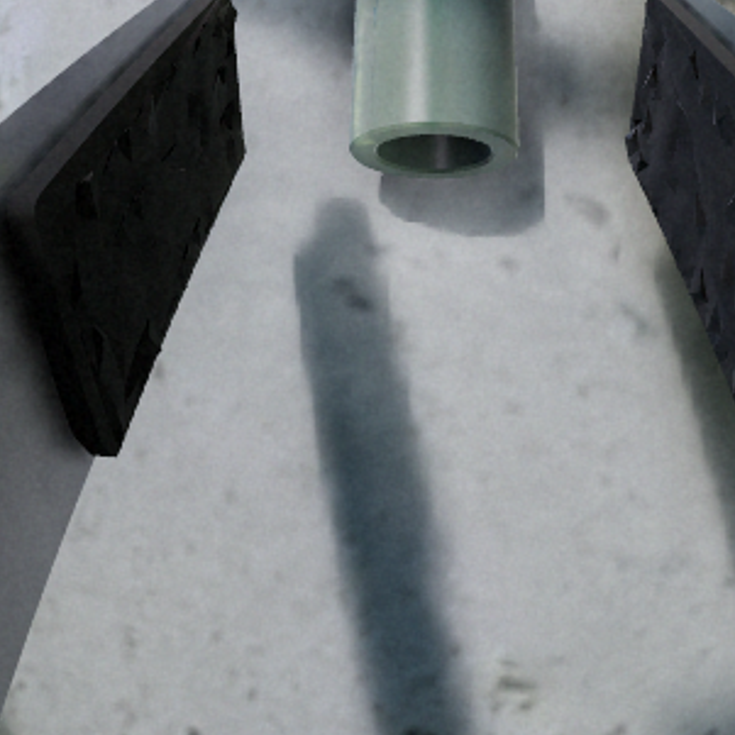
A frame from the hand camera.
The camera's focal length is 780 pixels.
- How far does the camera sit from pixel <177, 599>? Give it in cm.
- 11.9 cm
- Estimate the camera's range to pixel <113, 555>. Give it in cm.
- 12.0 cm
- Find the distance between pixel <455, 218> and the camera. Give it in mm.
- 119 mm
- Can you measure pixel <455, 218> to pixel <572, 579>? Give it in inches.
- 2.3 in
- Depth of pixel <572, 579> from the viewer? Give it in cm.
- 11.5 cm
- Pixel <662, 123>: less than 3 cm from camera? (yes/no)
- no
